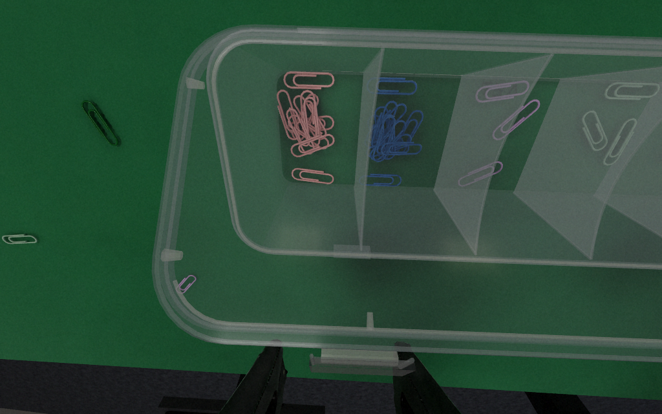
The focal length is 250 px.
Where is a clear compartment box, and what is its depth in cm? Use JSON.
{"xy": [467, 173], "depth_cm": 6.3}
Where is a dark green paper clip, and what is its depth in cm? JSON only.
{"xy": [95, 123], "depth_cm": 15.4}
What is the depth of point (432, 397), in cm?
6.4
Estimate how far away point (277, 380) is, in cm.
7.9
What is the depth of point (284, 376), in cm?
8.8
